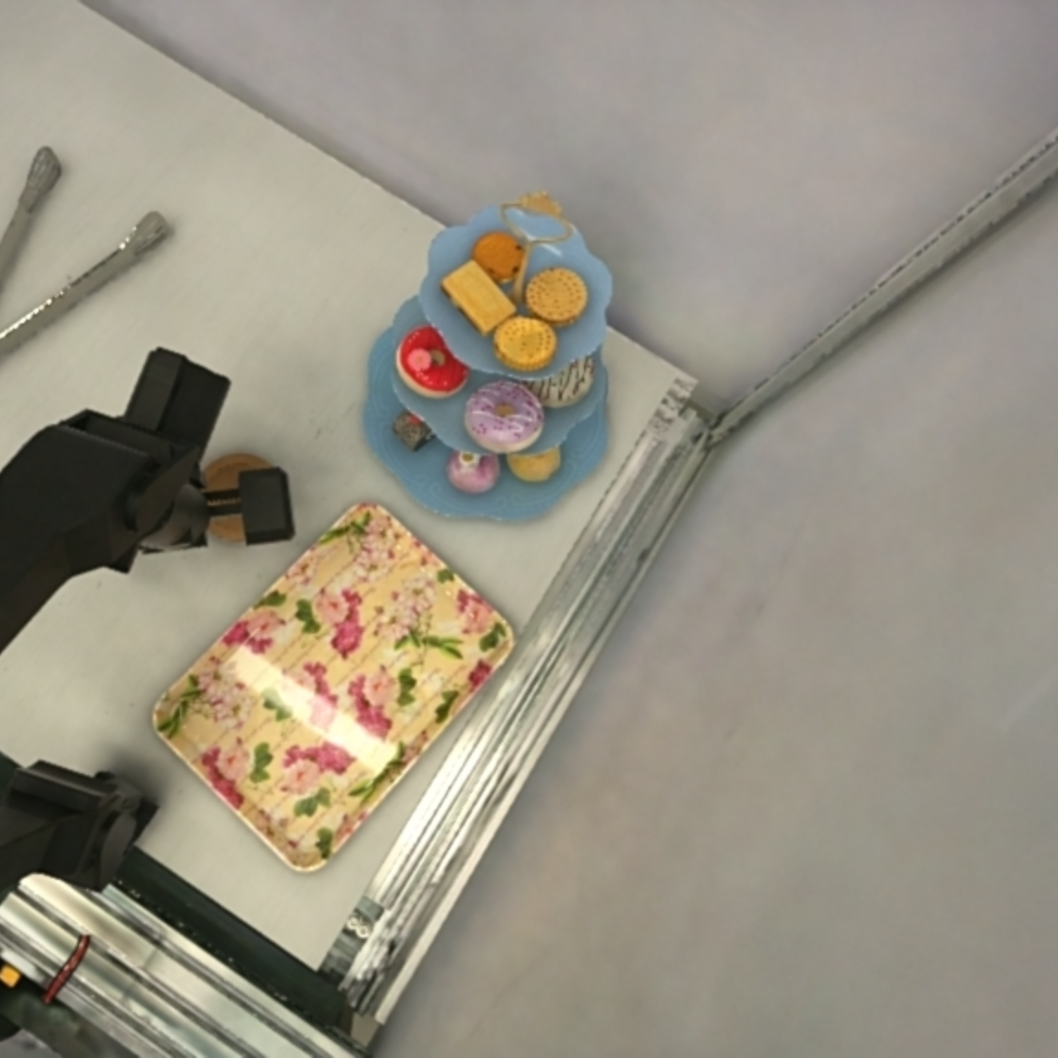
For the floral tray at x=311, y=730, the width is 29.9 centimetres.
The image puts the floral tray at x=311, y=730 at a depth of 67.5 centimetres.
